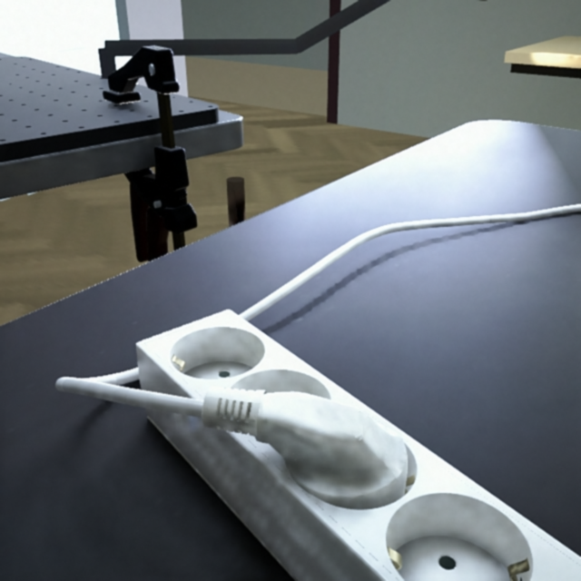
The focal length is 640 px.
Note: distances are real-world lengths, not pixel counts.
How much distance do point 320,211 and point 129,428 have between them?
0.285m

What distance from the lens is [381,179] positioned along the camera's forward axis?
1.955 feet

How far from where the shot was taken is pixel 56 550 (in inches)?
8.88

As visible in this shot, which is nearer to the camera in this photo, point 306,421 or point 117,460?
point 306,421

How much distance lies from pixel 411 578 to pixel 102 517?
0.117m

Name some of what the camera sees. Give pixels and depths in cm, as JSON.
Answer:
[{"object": "power cord", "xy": [330, 260], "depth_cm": 39.5}]

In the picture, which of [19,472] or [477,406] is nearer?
[19,472]

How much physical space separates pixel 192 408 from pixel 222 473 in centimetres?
4.3

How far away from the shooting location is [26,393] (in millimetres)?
306

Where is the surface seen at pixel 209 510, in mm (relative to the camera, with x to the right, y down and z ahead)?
(-31, 83, 242)

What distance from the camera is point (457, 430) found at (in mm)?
282

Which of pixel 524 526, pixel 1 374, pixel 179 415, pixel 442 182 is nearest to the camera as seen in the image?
pixel 524 526

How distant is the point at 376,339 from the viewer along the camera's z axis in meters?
0.348

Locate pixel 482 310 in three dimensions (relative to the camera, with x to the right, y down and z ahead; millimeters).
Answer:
(113, 11, 377)

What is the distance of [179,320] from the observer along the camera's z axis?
0.367 m

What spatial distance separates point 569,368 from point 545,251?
0.147m

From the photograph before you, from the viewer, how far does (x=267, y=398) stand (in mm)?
205

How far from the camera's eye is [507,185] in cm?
57.8
